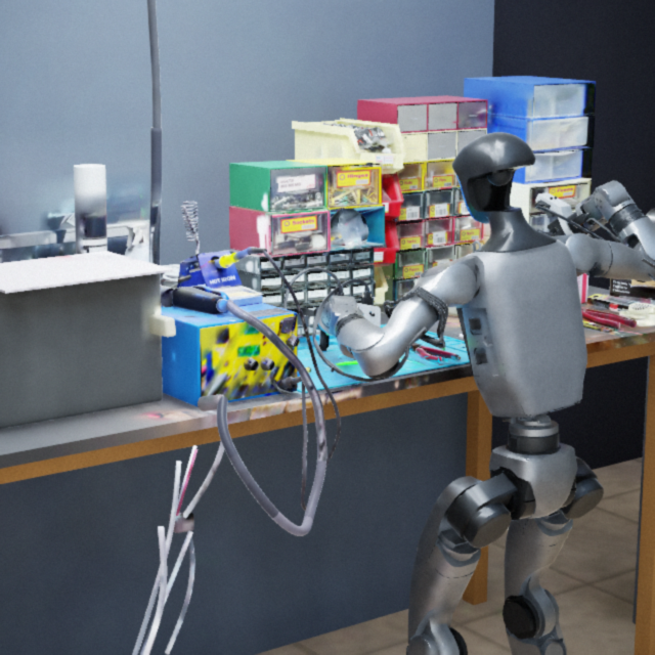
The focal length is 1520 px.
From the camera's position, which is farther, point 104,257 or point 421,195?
point 421,195

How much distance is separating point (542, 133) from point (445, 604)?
1064 mm

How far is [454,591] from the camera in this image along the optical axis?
8.809 ft

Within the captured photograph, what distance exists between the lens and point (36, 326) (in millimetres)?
2327

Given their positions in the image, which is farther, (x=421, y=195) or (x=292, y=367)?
(x=421, y=195)

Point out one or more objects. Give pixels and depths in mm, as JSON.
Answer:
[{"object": "large drawer modules", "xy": [303, 188], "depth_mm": 2831}, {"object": "white rectangular slab", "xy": [18, 272], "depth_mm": 2362}, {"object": "hot air hose", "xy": [317, 408], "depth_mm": 2486}]

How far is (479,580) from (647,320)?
104.5cm

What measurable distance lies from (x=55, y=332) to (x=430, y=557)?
0.784 m

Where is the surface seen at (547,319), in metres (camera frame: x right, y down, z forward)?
(0.372, -0.013, 2.581)

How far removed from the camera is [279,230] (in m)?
2.811

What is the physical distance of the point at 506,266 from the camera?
254.1cm

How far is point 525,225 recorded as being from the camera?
2.597 meters

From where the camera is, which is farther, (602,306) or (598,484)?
(602,306)

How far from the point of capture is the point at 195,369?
243.0 centimetres

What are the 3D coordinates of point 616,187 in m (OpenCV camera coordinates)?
(0.537, -0.260, 2.830)

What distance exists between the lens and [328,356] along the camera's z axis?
278.3 centimetres

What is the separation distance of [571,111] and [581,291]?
0.385 meters

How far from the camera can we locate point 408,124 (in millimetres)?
3155
